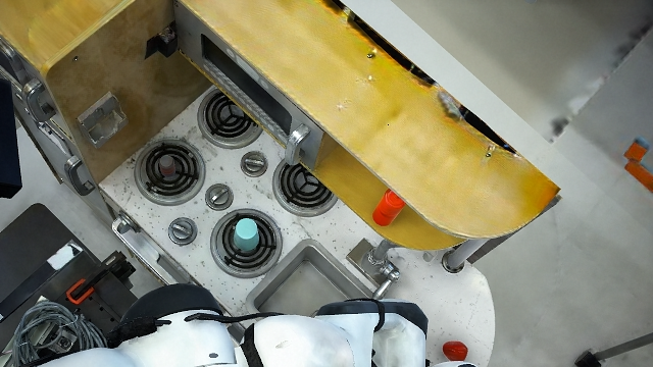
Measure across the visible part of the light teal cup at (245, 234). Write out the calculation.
Real size: about 4.5 cm
Edges: (233, 234), (258, 234)
Size in the image = 258 - 233 = 25 px
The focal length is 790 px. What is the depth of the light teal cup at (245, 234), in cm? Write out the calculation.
Distance from the camera = focal length * real size / size in the image = 790 * 4.5 / 25 = 142.2 cm
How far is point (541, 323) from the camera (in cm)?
208.1
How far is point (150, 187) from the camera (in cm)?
148.6
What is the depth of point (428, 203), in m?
1.105
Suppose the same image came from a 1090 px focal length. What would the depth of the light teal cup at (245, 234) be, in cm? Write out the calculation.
Distance from the camera = focal length * real size / size in the image = 1090 * 4.5 / 25 = 196.2 cm
